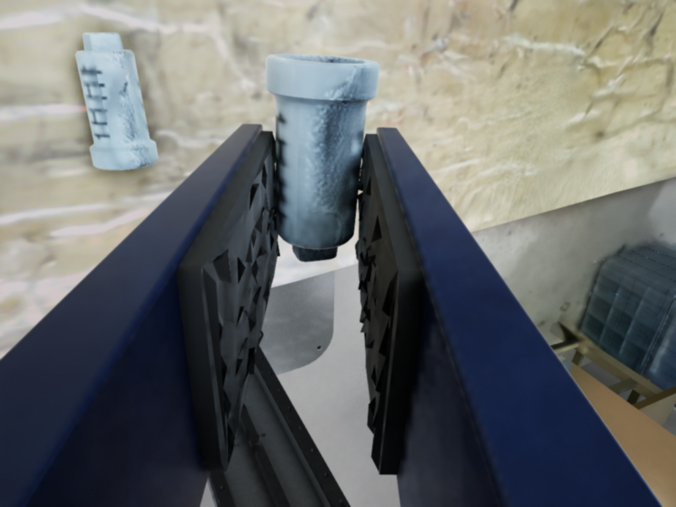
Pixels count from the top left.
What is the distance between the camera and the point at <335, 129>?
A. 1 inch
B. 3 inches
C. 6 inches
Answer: B
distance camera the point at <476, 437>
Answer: 1 inch
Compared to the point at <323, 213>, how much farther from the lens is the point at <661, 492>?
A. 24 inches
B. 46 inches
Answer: B
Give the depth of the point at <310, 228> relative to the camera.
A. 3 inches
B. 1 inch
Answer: A
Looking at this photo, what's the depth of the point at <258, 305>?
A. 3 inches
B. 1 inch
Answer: A
